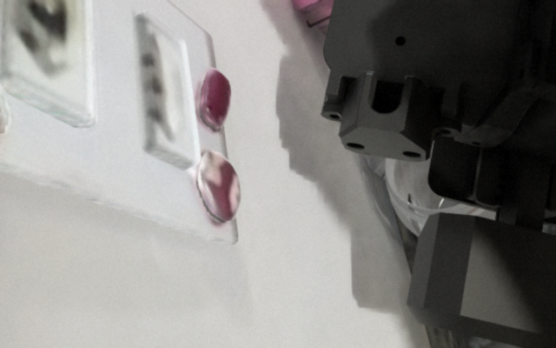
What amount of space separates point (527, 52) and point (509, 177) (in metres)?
0.064

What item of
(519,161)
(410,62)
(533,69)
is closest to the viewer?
(533,69)

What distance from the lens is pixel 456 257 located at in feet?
0.630

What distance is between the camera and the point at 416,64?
0.176 metres

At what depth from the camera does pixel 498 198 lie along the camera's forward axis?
8.39 inches

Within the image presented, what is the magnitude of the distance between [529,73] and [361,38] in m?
0.052

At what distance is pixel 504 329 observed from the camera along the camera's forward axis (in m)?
0.188

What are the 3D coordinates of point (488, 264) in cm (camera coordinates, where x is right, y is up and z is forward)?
(7.0, -3.0, 19.0)

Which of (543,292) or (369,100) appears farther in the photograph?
(543,292)

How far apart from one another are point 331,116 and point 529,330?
9.5 cm

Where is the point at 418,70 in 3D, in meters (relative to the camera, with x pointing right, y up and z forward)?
(0.043, 0.032, 0.176)

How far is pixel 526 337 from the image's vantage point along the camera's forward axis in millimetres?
189

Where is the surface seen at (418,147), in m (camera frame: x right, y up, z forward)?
(0.042, 0.008, 0.173)

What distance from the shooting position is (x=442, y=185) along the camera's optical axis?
226 mm

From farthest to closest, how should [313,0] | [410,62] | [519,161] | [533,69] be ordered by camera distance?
[313,0] > [519,161] > [410,62] > [533,69]

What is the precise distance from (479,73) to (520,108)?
16 mm

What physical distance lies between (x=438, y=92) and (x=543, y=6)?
37mm

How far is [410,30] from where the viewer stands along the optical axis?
17.9cm

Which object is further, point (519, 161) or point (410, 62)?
point (519, 161)

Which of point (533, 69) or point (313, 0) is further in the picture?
point (313, 0)

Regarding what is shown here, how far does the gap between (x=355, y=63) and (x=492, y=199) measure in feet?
0.242

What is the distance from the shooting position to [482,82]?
171mm

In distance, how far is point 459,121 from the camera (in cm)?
17.8
